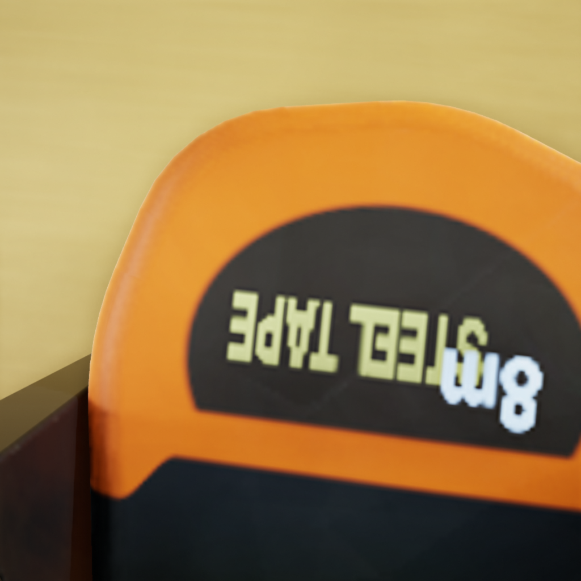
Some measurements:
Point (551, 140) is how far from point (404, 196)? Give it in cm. ~6.2 cm.
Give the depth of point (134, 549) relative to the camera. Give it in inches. ~2.9 in.
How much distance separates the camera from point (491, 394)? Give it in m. ~0.074 m.
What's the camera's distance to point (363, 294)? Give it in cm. ~7.6 cm.
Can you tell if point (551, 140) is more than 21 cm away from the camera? No.
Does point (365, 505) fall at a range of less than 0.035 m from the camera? No.
